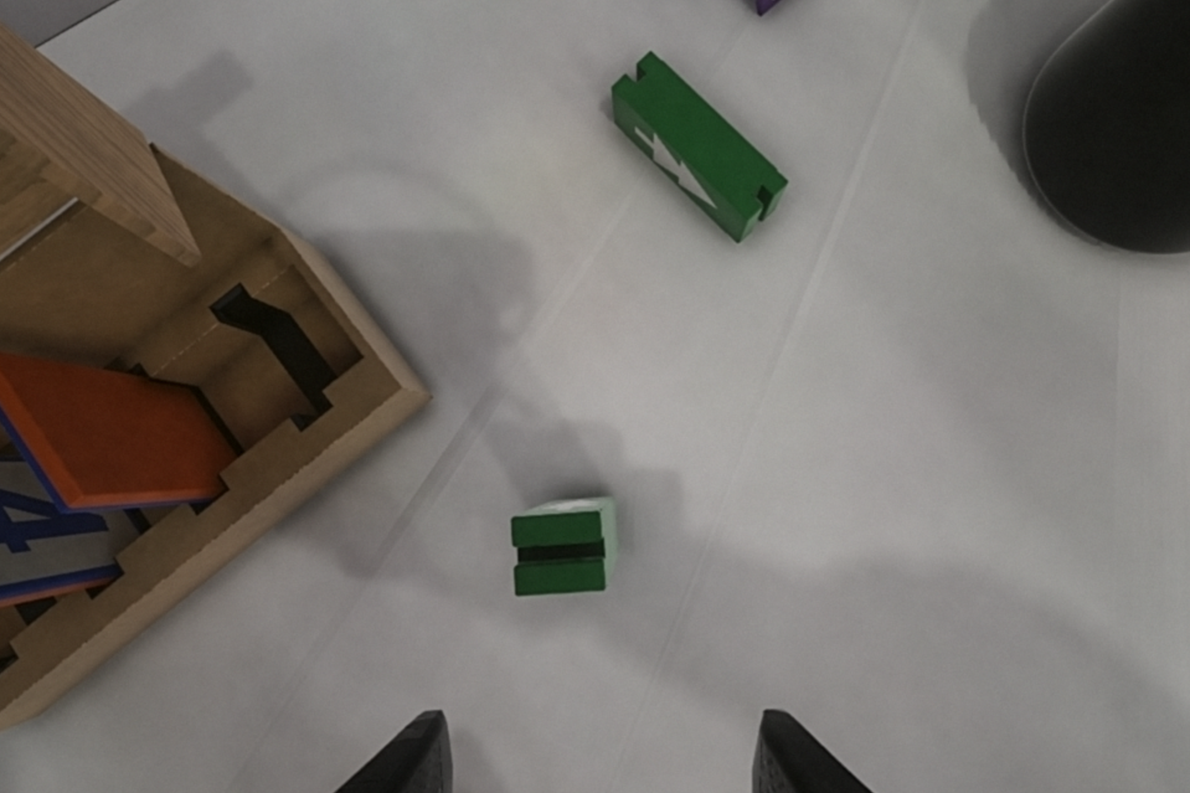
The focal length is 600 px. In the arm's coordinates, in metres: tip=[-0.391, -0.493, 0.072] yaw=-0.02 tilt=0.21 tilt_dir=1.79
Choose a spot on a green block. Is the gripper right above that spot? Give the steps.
Green block: pixel (556, 530)
Spot straight below the gripper: (626, 605)
Offset right in the picture ≈ -0.016 m
Offset up in the picture ≈ 0.035 m
Picture right, in the arm's axes = (cos(yaw), sin(yaw)) = (cos(-0.02), sin(-0.02)) = (1.000, -0.020)
Picture up, in the arm's axes = (-sin(yaw), cos(yaw)) = (0.020, 1.000)
Move = offset right × picture right + offset up × picture up = -0.016 × (1.000, -0.020) + 0.035 × (0.020, 1.000) = (-0.015, 0.035) m
New position = tip + move = (-0.391, -0.493) + (-0.015, 0.035) = (-0.406, -0.458) m
Distance to move = √((-0.015)² + 0.035²) = 0.038 m
Lined up (within 0.02 m)? 0.038 ≥ 0.02, so no
